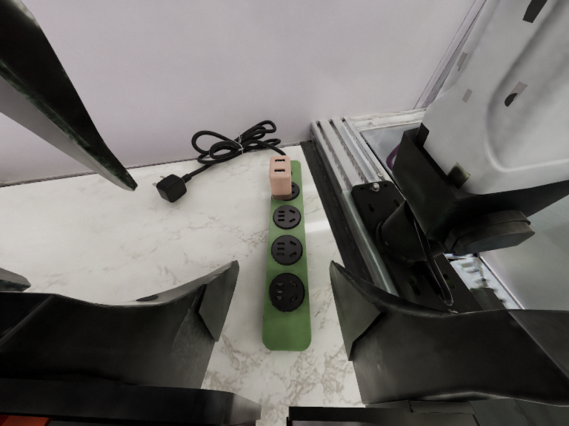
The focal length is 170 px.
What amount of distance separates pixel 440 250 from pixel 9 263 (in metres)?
0.537

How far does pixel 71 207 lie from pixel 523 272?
2.122 ft

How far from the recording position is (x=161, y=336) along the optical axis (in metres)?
0.063

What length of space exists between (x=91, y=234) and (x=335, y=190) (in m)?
0.387

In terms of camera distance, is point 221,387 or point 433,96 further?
point 433,96

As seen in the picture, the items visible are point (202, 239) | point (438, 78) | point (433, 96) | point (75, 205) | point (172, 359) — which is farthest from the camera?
point (433, 96)

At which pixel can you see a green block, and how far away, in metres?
(291, 251), 0.196 metres

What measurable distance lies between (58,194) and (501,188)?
1.820 ft

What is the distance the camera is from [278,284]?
18.1 cm

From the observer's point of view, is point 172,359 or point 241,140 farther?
point 241,140

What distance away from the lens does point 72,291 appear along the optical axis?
212 mm

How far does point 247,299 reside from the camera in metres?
0.199

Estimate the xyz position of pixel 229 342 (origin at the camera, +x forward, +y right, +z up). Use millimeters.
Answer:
(178, -58, -136)

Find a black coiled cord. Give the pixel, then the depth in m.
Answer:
(173, 182), 0.258 m

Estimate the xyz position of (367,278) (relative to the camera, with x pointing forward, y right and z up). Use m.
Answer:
(0.219, 0.107, -0.084)

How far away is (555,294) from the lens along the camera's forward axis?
186 millimetres

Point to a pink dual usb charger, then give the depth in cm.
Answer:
[278,182], 20.4 cm

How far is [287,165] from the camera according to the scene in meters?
0.207

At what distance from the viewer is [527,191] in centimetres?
9.0

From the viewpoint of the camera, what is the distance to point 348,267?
223 mm
